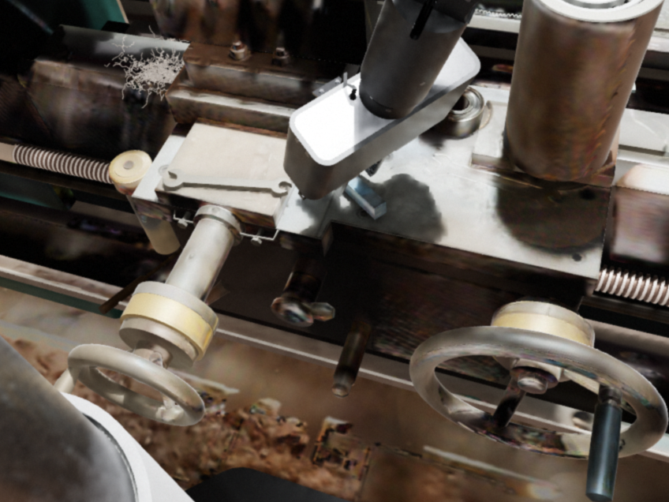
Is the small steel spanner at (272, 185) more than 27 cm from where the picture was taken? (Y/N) Y
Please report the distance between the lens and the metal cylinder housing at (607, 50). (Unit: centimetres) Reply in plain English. Along the camera's viewing axis, the metal cylinder housing at (607, 50) is 46.2 cm out.
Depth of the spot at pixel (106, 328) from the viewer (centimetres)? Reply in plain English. The camera is separated from the spot at pixel (106, 328) by 140.2 cm.
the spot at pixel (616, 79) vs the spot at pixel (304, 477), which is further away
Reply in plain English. Of the two, the spot at pixel (616, 79) and the spot at pixel (304, 477), the farther is the spot at pixel (304, 477).
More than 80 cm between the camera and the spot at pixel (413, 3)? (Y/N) N
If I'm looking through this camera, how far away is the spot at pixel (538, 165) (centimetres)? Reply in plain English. The range from the camera to the spot at pixel (538, 165) is 58.2 cm.
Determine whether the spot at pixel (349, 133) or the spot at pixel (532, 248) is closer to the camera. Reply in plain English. In the comparison between the spot at pixel (349, 133) and the spot at pixel (532, 248), the closer to the camera is the spot at pixel (349, 133).
